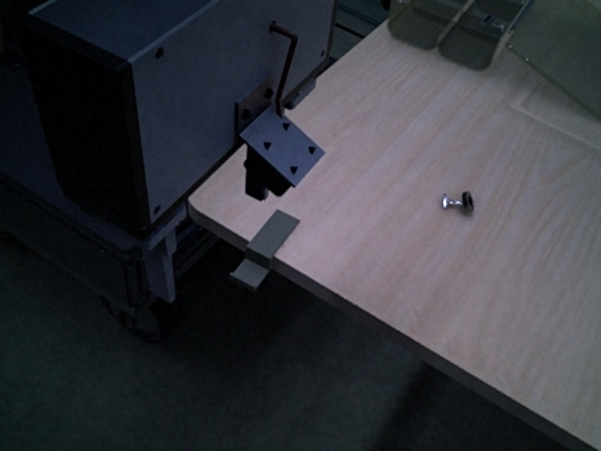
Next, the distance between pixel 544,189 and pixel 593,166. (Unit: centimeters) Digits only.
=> 6.6
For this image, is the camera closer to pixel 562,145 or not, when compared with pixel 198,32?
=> Nope
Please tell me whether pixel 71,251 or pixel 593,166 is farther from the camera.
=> pixel 71,251
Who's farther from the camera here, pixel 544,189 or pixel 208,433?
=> pixel 208,433
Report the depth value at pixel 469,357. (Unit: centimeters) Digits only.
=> 44.9
